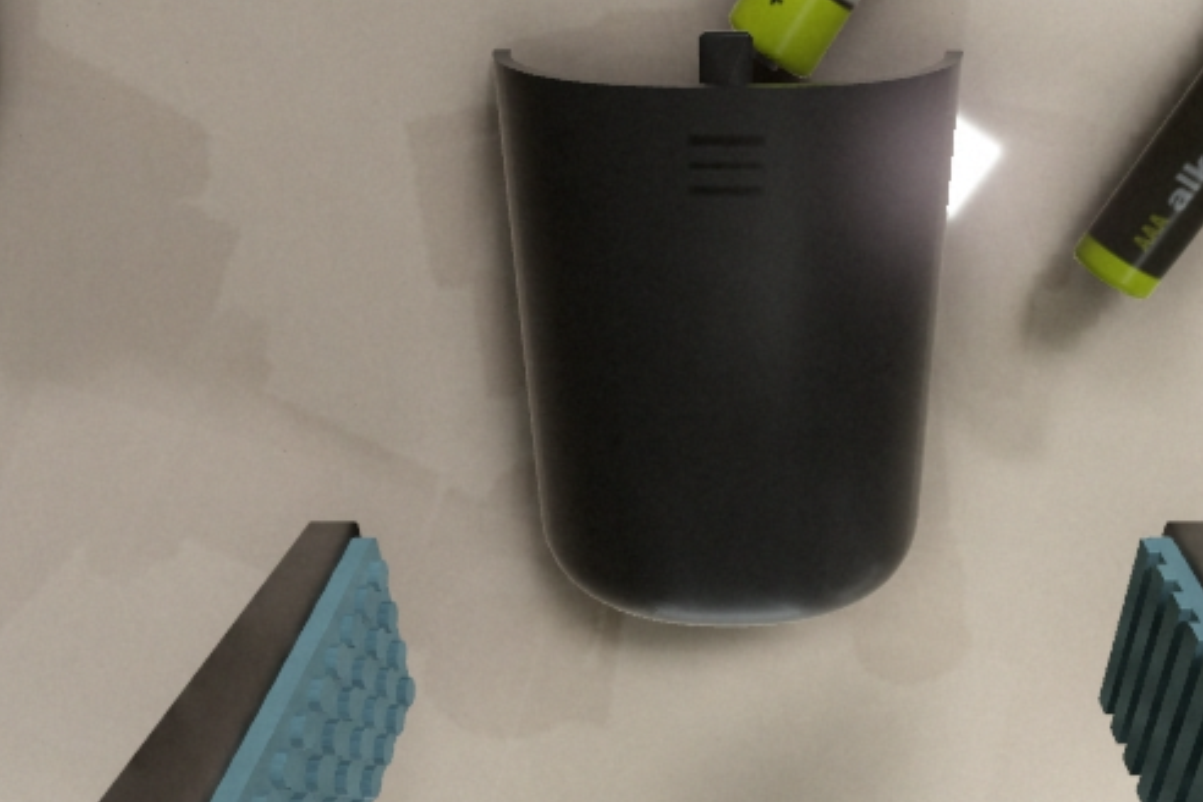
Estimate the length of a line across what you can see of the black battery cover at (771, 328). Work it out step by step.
Actual span ≈ 4.8 cm
Opposite edges: (521, 328), (936, 328)
Apparent span = 936 − 521 = 415 px
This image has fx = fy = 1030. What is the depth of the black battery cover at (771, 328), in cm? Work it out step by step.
Depth = focal length × actual span / apparent span = 1030 × 4.8 / 415 = 11.9 cm
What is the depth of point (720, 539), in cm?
12.4
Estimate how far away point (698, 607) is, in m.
0.13
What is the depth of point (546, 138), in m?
0.10
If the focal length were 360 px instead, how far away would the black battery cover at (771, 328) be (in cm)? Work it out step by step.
Depth = focal length × actual span / apparent span = 360 × 4.8 / 415 = 4.2 cm
